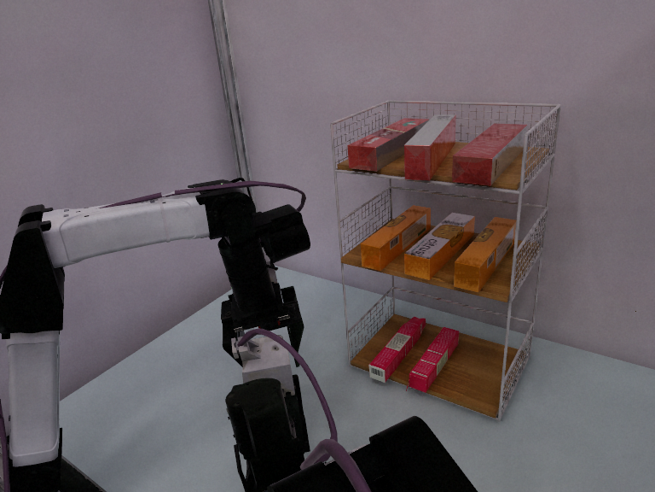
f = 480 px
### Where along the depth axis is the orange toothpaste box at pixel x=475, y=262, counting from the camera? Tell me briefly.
71.9 centimetres.

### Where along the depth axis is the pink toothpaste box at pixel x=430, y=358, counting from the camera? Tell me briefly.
91.1 centimetres.

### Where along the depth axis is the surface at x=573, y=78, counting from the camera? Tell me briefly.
78.9 centimetres.

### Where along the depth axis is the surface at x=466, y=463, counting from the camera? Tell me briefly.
75.1 centimetres.

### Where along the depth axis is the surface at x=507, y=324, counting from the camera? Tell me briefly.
73.3 centimetres.

